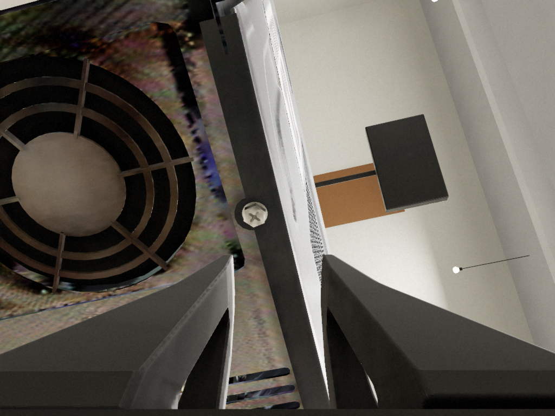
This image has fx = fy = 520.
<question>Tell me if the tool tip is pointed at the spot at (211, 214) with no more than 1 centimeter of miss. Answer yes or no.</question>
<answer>no</answer>
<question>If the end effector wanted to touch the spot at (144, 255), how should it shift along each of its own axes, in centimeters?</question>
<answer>4.3 to the left / 1.3 down / 3.3 forward</answer>
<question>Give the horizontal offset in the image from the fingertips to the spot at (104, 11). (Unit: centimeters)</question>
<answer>4.5 to the left</answer>
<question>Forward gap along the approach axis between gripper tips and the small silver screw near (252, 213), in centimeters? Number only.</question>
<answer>2.8</answer>
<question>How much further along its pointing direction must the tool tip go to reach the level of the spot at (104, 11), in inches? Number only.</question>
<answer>1.3</answer>
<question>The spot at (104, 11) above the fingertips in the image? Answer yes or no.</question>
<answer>yes</answer>
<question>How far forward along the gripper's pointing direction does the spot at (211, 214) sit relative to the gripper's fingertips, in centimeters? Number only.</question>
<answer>3.3</answer>
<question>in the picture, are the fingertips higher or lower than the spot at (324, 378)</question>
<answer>higher</answer>
